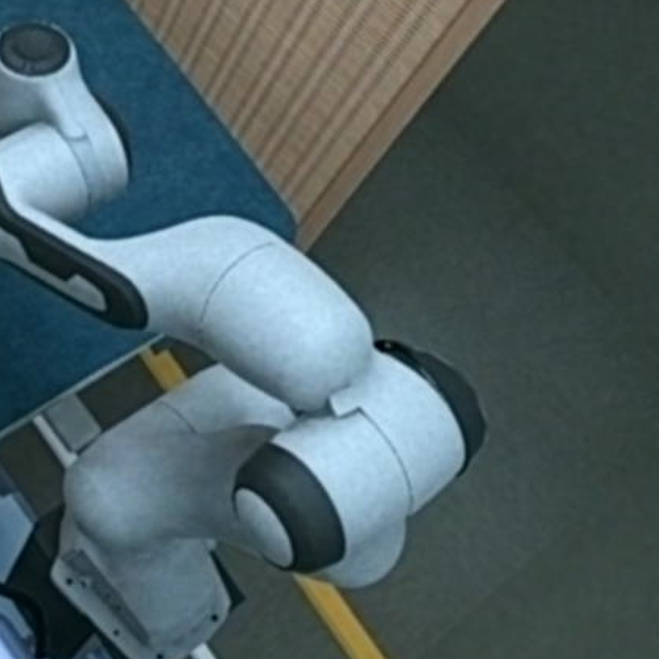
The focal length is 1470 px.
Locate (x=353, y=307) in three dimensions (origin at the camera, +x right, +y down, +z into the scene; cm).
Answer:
(1.8, -1.7, 114.6)

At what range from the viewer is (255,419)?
1450 millimetres

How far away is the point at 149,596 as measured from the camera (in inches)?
65.16

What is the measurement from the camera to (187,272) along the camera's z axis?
3.829 feet

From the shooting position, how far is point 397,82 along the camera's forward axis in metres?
2.029

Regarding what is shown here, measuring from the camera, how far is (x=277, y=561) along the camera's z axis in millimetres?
1141

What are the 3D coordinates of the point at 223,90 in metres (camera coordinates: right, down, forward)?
(-0.165, -0.376, 2.303)

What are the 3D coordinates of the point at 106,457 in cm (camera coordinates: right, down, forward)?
(-21.0, 12.1, 139.4)

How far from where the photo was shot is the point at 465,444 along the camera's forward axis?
118.5 centimetres

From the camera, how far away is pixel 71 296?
1229 mm

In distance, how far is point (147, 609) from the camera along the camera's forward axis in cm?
166.0

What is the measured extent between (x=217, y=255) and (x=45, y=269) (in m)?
0.164

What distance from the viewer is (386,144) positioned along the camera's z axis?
2.127 m

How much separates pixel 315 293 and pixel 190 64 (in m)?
1.259
